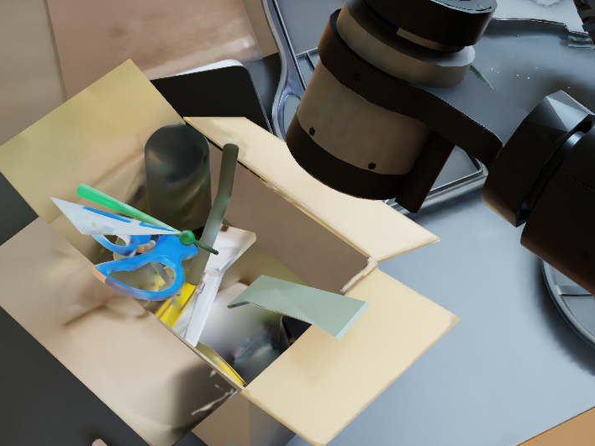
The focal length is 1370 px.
- If I'm looking through this camera, how far away is the dark grey-green bar at [230, 158] (millimeters)? Leave out the unit.
= 925
- Work out how far the grey-green rectangular strip at [330, 312] is from the camera's viewpoint. Measure in millimeters. Leave out the unit.
= 846
- Let me know the depth of the spot at pixel [107, 169]. Measure in millimeters. Leave out the unit.
= 928
